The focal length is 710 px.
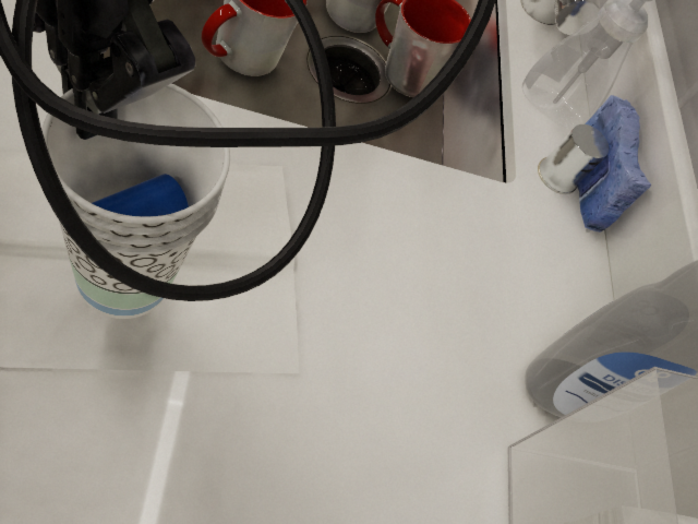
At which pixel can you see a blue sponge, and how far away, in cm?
(602, 198), 66.0 cm

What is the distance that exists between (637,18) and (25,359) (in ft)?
1.885

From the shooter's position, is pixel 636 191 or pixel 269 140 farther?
pixel 636 191

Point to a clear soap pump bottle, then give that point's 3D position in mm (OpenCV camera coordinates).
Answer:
(588, 72), at (230, -181, 683)

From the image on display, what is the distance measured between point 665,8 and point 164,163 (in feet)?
1.797

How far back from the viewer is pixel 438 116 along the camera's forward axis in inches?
36.88

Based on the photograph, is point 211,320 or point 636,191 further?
point 636,191

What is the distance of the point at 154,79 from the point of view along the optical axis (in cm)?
28.9

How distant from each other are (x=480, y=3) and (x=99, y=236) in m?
0.222

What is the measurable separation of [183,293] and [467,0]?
2.822 ft

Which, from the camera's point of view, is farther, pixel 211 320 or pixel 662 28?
pixel 662 28

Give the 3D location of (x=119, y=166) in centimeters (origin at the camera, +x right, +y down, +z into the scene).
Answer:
(-13.4, -5.6, 41.6)

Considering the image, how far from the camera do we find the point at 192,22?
2.894 feet

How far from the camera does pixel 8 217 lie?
19.63 inches

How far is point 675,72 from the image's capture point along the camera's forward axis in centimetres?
66.5

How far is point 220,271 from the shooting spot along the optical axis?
1.753 feet

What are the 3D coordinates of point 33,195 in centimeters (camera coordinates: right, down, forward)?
(-22.8, -4.8, 51.5)

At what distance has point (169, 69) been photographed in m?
0.294

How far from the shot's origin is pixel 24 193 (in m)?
0.514
